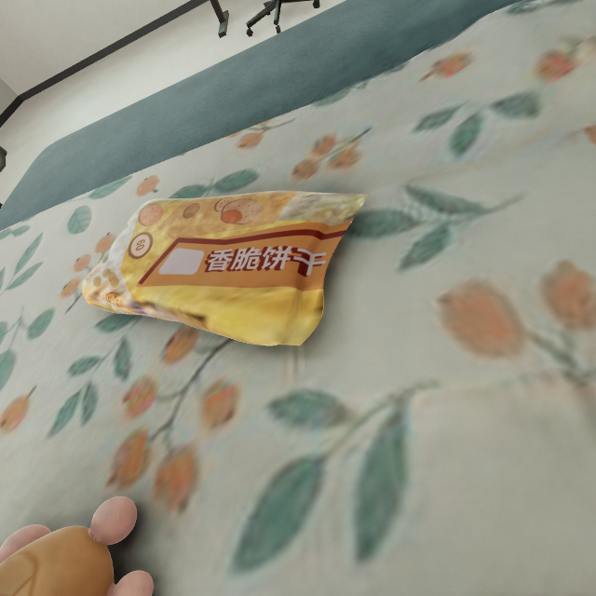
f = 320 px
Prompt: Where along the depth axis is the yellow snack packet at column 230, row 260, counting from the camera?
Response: approx. 15.9cm

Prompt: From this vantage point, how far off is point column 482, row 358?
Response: approx. 11.2cm

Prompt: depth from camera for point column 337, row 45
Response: approx. 29.2cm

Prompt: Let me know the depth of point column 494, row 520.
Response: approx. 8.9cm

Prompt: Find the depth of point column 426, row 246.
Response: approx. 14.4cm

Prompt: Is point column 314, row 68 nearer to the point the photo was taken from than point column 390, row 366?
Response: no

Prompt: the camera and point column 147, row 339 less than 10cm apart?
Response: no

